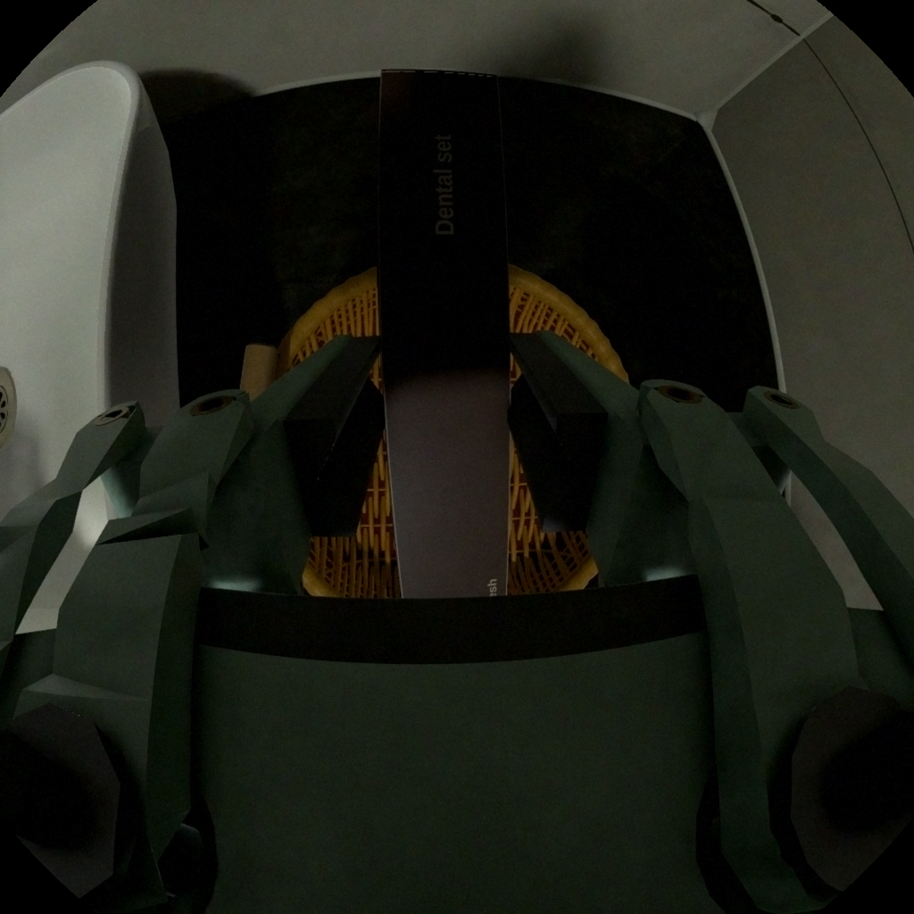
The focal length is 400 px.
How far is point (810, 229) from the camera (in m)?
0.198
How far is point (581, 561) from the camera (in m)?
0.214
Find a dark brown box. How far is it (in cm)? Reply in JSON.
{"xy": [442, 255], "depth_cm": 8.6}
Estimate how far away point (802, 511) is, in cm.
26.9
